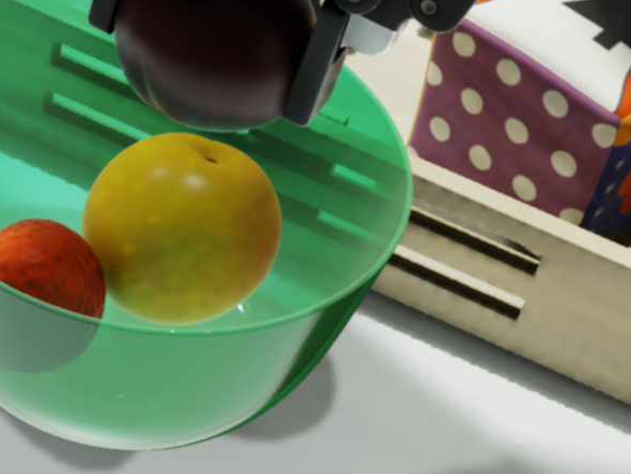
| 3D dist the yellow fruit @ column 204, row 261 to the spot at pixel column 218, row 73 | 4.3 in. |
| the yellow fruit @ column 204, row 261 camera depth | 24.6 in. |
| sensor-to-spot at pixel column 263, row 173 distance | 25.5 in. |
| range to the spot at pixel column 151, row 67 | 21.0 in. |
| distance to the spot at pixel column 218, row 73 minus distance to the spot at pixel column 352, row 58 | -10.0 in. |
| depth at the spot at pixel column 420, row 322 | 27.3 in. |
